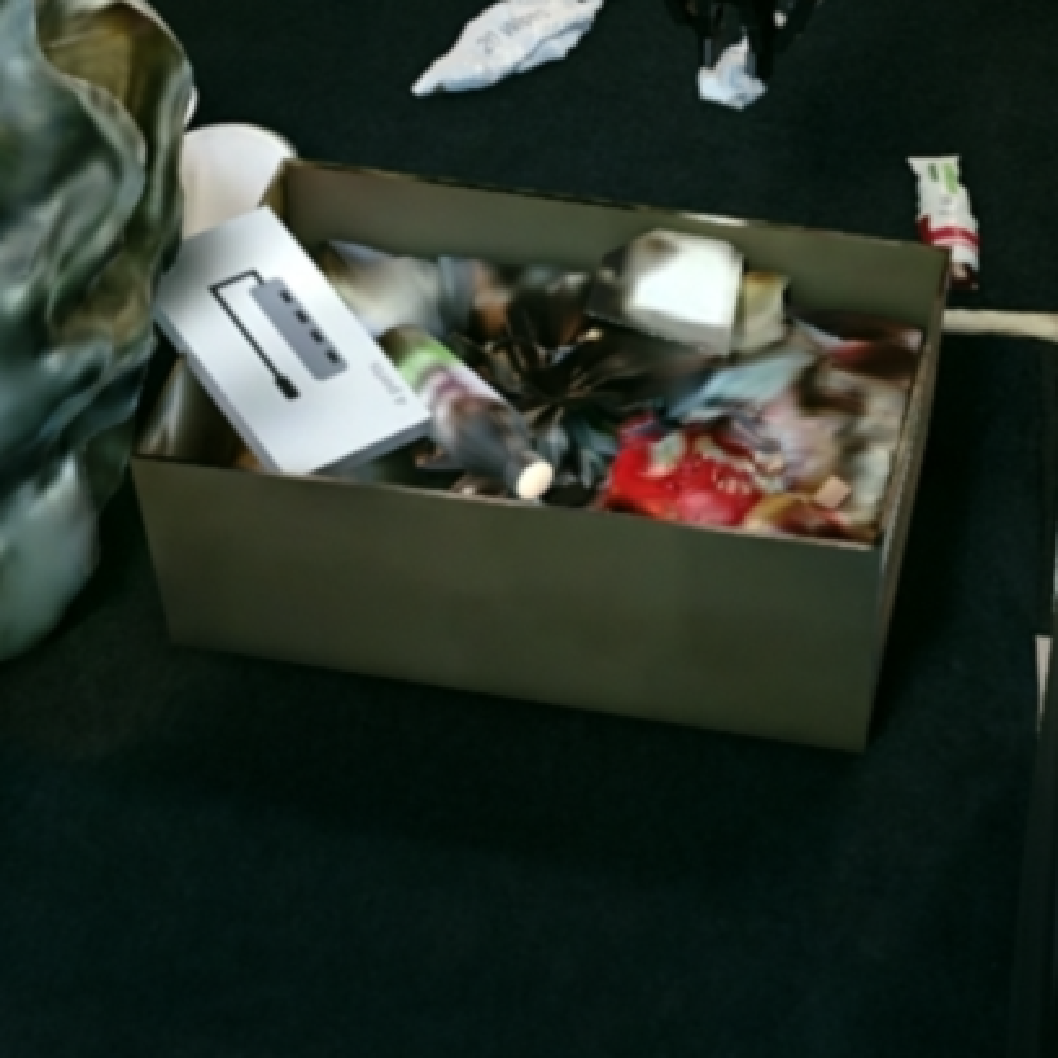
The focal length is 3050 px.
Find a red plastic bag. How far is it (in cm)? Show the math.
Position in the image: (680, 478)
Edges: (619, 454), (787, 475)
Span in pixels = √((787 − 619)² + (475 − 454)²) = 169 px
Physical span ≈ 11.3 cm
Depth = focal length × physical span / span in pixels = 3050 × 11.3 / 169 = 203.9 cm
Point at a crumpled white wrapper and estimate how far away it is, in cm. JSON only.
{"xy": [519, 45], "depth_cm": 256.6}
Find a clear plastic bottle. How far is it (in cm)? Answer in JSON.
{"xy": [488, 449], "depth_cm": 200.5}
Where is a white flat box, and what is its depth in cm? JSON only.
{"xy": [312, 418], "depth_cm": 200.4}
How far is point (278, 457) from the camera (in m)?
1.977
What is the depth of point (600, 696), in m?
2.032
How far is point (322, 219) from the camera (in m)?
2.221
